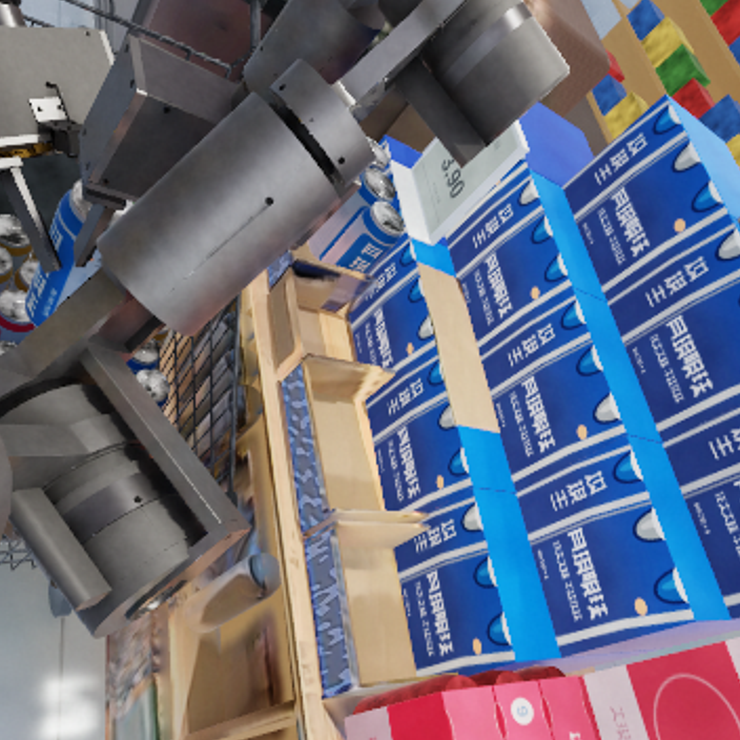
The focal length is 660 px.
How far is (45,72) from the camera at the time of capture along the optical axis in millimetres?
560

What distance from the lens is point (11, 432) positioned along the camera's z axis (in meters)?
0.293

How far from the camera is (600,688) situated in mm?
686

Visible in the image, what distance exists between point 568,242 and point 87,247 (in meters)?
0.598

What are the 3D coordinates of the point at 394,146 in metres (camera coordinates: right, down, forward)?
(0.039, -0.344, 1.079)

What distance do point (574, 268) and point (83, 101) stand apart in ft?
1.862

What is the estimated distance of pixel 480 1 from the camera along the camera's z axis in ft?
1.119

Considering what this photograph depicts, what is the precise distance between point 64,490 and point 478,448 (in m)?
0.565

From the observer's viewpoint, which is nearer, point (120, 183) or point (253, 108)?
point (253, 108)

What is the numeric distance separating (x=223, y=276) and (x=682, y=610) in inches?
21.14

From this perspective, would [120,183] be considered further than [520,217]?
No

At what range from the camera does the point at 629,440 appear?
2.306 ft

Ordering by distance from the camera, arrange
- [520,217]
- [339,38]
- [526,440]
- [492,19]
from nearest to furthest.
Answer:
[492,19] < [339,38] < [526,440] < [520,217]

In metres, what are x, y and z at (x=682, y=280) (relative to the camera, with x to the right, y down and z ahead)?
(0.358, -0.099, 0.771)

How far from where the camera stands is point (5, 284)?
3.264 ft

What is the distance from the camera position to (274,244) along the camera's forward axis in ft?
1.174

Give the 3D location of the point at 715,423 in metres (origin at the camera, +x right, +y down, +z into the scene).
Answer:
(0.369, 0.059, 0.701)

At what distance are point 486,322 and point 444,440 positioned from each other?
0.621ft

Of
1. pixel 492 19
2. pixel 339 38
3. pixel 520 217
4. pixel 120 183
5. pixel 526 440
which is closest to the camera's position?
pixel 492 19

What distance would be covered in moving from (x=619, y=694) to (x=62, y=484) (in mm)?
611

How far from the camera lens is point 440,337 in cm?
88.1

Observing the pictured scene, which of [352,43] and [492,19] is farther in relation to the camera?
[352,43]

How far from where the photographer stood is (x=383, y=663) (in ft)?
2.482
